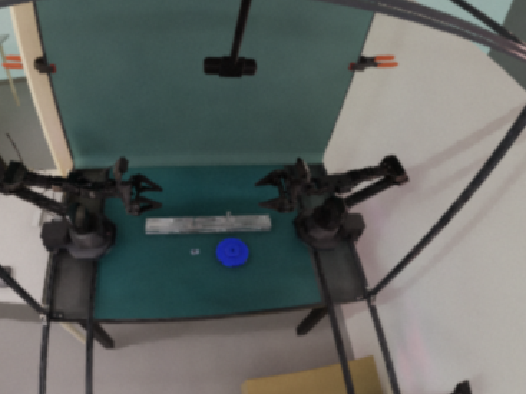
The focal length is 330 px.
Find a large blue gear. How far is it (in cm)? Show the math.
Position in the image: (232, 248)
Opposite edges: (216, 252), (247, 252)
Size in the image = 247 - 216 = 31 px
Actual size ≈ 11.9 cm
Distance = focal length * actual size / size in the image = 330 * 11.9 / 31 = 126.7 cm
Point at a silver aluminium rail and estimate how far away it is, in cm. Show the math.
Position in the image: (182, 227)
Opposite edges: (146, 224), (270, 220)
Size in the image = sqrt((270 - 146)^2 + (224 - 220)^2) = 124 px
Actual size ≈ 49.8 cm
Distance = focal length * actual size / size in the image = 330 * 49.8 / 124 = 132.5 cm
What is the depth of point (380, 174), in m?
1.080
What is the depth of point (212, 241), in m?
1.271
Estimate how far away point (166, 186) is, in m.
1.420
